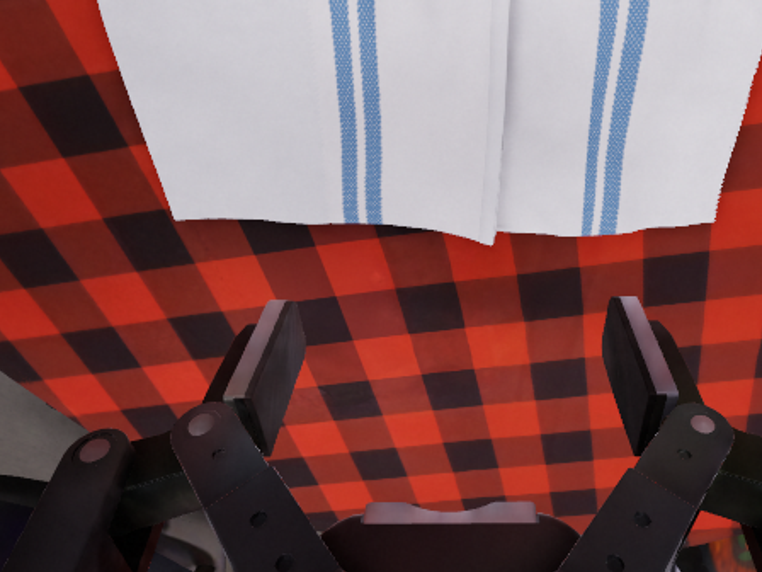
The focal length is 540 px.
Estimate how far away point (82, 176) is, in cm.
31.2
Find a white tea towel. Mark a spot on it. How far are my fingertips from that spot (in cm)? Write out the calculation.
Where the fingertips would meet: at (453, 290), depth ≈ 16.3 cm
White tea towel: at (368, 126), depth ≈ 27.5 cm
Forward = object depth − fingertip depth = 27.5 − 16.3 = 11.2 cm
Right of the fingertips ≈ -4.5 cm
Down from the fingertips ≈ -7.6 cm
Straight-line distance = √(forward² + right² + down²) = √(11.2² + (-4.5)² + (-7.6)²) = 14.3 cm
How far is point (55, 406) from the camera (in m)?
0.42
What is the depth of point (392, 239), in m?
0.33
